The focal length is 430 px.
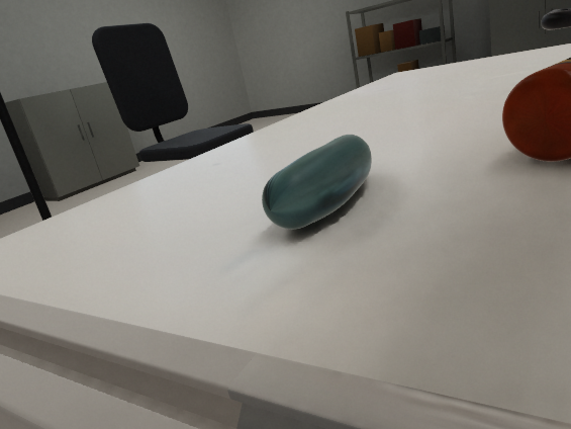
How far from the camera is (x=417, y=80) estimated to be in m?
0.49

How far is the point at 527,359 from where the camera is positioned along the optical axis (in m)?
0.07

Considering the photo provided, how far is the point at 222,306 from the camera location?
111 mm

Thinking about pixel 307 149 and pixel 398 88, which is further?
pixel 398 88

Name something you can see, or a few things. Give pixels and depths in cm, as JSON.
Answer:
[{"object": "green cucumber", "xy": [314, 185], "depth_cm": 13.7}, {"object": "red bottle", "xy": [549, 131], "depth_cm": 15.3}]

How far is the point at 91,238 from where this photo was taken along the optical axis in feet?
0.62

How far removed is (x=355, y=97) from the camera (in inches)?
18.17

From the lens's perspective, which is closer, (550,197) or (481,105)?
(550,197)

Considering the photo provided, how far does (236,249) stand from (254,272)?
20 millimetres

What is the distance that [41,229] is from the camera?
0.719 feet

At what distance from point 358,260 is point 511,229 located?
1.66 inches

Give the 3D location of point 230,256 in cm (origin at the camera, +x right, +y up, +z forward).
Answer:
(-1.8, -1.3, 13.9)

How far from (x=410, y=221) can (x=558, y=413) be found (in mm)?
78

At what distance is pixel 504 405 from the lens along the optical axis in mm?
66

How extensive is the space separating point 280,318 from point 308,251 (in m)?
0.03

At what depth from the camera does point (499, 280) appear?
9.6 centimetres

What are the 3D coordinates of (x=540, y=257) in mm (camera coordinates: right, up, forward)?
(59, -10, 102)

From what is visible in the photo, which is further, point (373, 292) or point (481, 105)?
point (481, 105)
